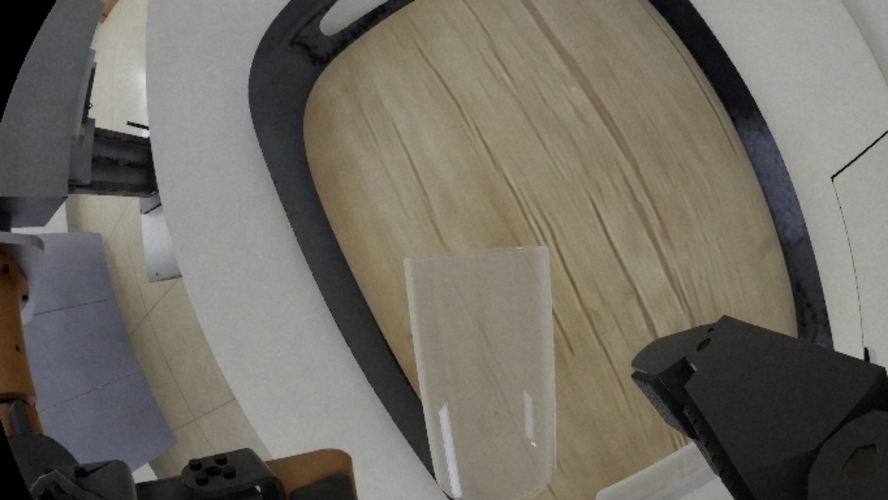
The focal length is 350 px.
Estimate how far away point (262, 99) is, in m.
0.171
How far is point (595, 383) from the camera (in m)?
0.192
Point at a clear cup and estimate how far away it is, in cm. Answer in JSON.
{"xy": [475, 414], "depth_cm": 13.1}
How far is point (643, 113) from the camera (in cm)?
17.5
